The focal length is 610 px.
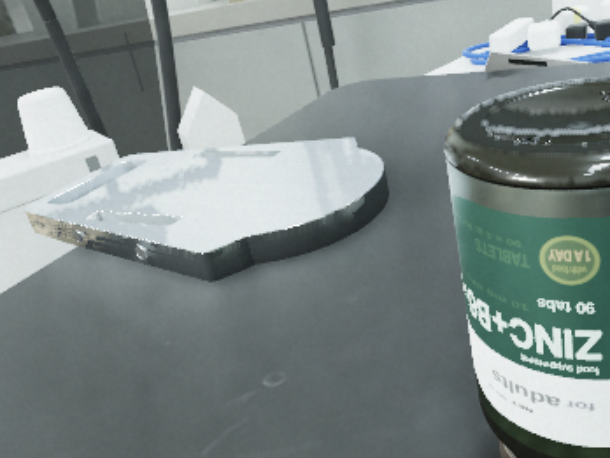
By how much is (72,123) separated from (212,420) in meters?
0.710

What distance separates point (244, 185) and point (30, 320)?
6.17 inches

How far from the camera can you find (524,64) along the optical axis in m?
0.621

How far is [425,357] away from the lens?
0.253m

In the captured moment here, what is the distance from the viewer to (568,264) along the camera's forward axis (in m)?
0.124

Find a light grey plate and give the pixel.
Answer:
[249,199]

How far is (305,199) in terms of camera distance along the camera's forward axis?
0.384 metres

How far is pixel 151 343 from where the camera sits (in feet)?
1.029

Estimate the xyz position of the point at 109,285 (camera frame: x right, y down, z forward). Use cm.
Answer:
(-11.7, 3.4, 38.4)

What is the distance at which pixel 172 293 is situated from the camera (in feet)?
1.165

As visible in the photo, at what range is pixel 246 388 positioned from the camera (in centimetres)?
26.3

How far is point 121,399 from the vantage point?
0.911 ft

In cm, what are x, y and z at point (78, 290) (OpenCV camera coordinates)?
(-13.7, 3.7, 38.8)
